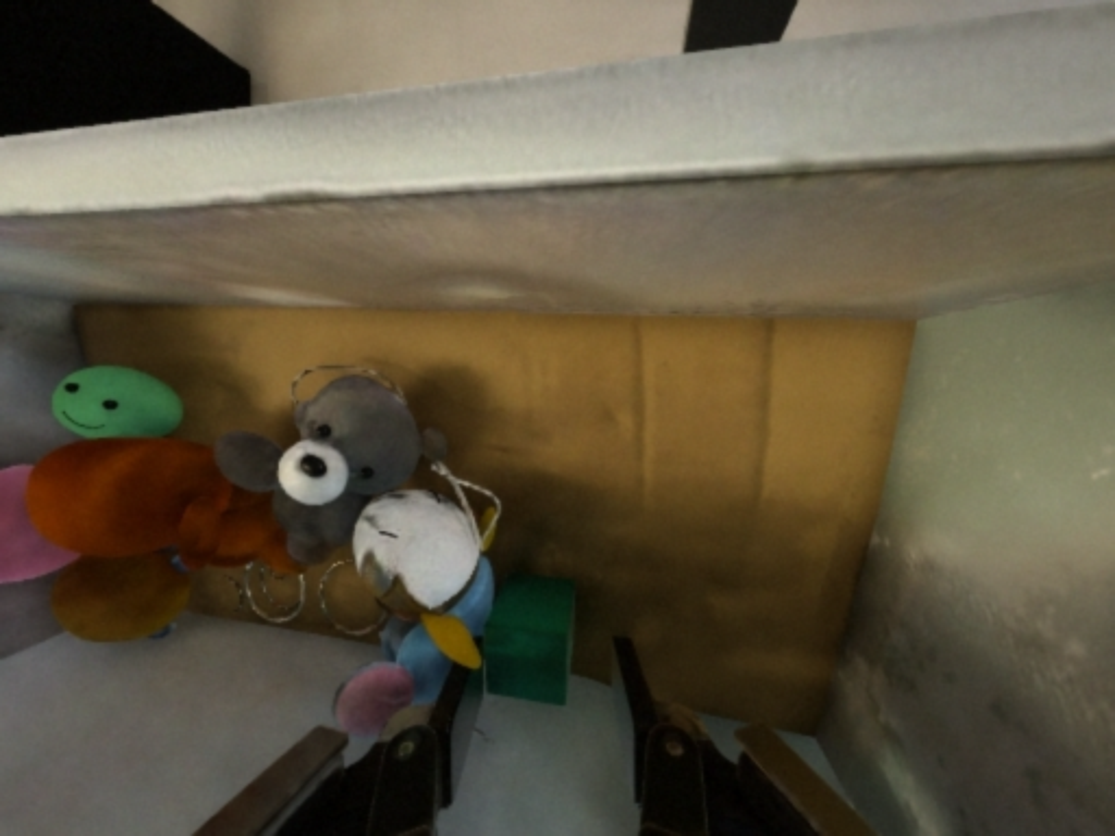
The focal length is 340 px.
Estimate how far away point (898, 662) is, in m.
0.095
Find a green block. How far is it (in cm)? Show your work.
Location: (543, 628)
Endpoints: (483, 632), (572, 642)
Size in the image = √((572 - 483)² + (642 - 632)²) = 90 px
Real size ≈ 3.1 cm
Depth = focal length × real size / size in the image = 340 × 3.1 / 90 = 11.7 cm
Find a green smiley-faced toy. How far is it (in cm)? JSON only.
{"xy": [83, 397], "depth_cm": 11.9}
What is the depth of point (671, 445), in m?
0.115
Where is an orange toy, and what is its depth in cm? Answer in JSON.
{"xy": [92, 497], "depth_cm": 9.6}
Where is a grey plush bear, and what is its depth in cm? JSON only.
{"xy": [316, 517], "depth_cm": 10.9}
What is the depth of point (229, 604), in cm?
16.8
